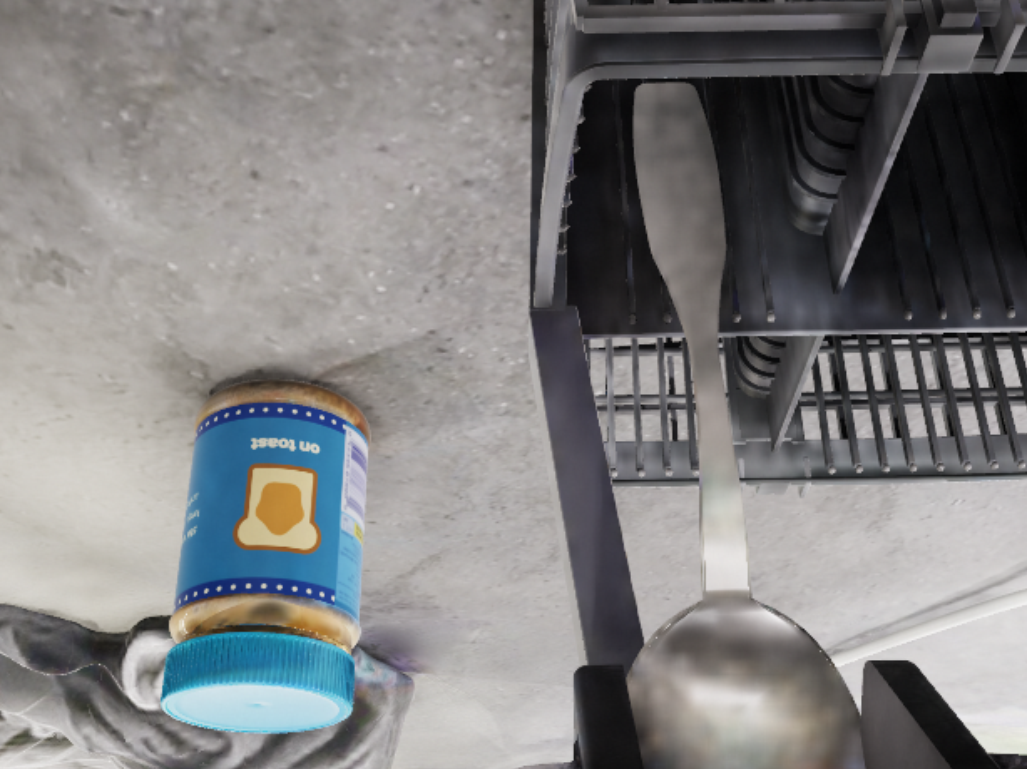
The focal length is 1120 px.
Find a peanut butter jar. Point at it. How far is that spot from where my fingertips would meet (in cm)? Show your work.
Where the fingertips would meet: at (739, 718), depth ≈ 17.0 cm
Peanut butter jar: at (265, 448), depth ≈ 44.4 cm
Ahead = object depth − fingertip depth = 44.4 − 17.0 = 27.4 cm
Right of the fingertips ≈ -14.1 cm
Down from the fingertips ≈ -3.9 cm
Straight-line distance = √(ahead² + right² + down²) = √(27.4² + (-14.1)² + (-3.9)²) = 31.1 cm
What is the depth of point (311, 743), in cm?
79.1
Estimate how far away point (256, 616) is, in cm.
41.1
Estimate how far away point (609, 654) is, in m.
0.190
